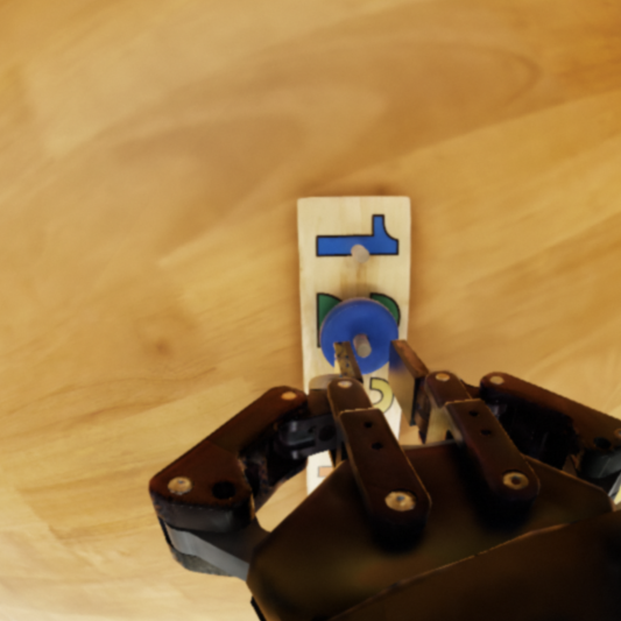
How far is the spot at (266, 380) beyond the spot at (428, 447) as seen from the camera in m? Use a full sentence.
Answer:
The spot at (266, 380) is more remote from the camera than the spot at (428, 447) by 0.118 meters.
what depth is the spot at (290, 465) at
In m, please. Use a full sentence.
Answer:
The spot at (290, 465) is at a depth of 0.118 meters.
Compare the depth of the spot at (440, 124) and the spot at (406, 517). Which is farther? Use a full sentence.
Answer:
Given the spot at (440, 124) and the spot at (406, 517), the farther one from the lens is the spot at (440, 124).
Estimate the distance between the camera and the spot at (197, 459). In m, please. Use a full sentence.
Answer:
The camera is separated from the spot at (197, 459) by 0.086 meters.
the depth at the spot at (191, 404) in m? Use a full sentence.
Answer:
From the lens, the spot at (191, 404) is about 0.214 meters away.
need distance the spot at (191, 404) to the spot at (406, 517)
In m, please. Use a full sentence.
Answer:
A string stretched from the spot at (191, 404) to the spot at (406, 517) would measure 0.175 meters.
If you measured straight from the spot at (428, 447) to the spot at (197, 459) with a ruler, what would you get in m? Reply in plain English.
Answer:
Straight-line distance, the spot at (428, 447) to the spot at (197, 459): 0.058 meters.
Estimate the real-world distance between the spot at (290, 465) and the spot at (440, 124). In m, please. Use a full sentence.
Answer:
Going straight from the spot at (290, 465) to the spot at (440, 124) covers 0.170 meters.
